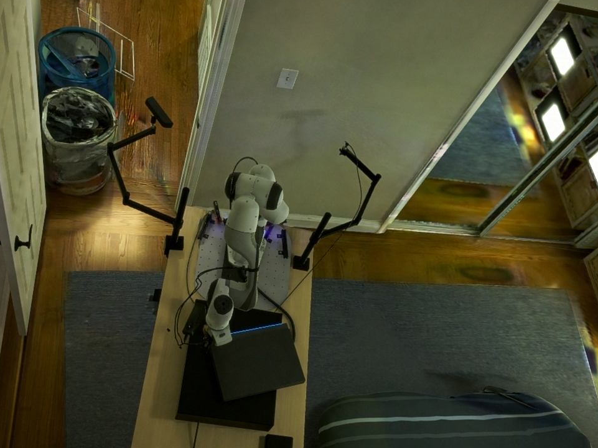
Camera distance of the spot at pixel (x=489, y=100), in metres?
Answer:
Around 3.4m.
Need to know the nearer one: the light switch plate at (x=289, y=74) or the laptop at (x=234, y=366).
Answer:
The laptop, I think.
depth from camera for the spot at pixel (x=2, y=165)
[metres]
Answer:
Depth: 2.3m.
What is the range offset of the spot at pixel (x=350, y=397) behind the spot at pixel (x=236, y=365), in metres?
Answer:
It's 0.9m farther away.
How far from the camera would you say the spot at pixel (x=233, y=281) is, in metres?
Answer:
Roughly 2.4m.
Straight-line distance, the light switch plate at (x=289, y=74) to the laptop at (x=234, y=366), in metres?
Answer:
approx 1.4m
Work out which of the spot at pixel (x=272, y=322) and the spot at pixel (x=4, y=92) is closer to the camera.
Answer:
That would be the spot at pixel (x=4, y=92).
